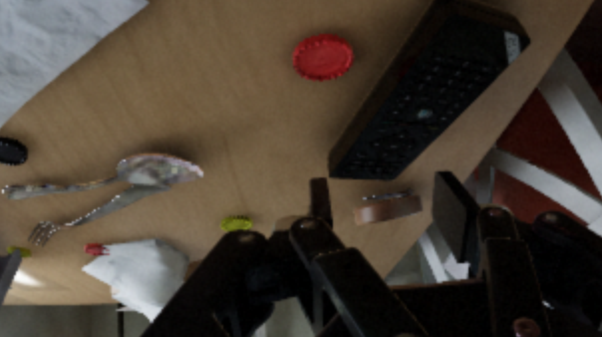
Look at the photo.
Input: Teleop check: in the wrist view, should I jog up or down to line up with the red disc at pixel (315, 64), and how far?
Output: Up 4.2 cm.
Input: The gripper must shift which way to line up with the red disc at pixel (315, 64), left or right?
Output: Left.
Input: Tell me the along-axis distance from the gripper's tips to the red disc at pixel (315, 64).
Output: Approximately 7.1 cm.
